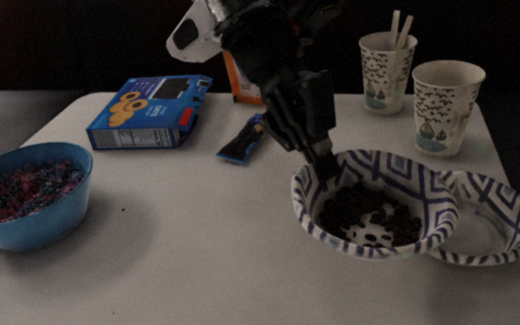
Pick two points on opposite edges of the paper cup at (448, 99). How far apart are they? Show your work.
Real size ≈ 13.3 cm
Edges: (448, 60), (448, 156)
Size in the image = 156 - 60 = 96 px
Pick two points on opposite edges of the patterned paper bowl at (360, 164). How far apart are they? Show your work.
Real size ≈ 14.3 cm
Edges: (293, 205), (457, 205)
Size in the image = 457 - 293 = 164 px
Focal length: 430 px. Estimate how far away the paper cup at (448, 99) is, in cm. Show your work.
Distance = focal length · real size / size in the image = 430 · 13.3 / 96 = 59.6 cm
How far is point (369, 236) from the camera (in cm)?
39.5
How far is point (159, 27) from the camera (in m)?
1.385
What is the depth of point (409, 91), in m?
1.298
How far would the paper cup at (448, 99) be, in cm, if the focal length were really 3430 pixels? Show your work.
Distance = focal length · real size / size in the image = 3430 · 13.3 / 96 = 475.2 cm
